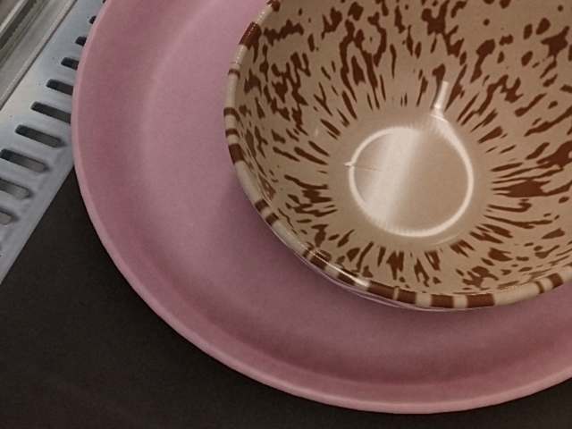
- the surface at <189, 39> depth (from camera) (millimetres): 230
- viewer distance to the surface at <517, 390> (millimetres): 154
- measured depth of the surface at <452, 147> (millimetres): 199
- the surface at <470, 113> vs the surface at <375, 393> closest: surface at <375, 393>
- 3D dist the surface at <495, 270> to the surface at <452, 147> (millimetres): 47
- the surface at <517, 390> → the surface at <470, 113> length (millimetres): 90
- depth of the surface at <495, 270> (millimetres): 170
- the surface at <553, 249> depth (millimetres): 160
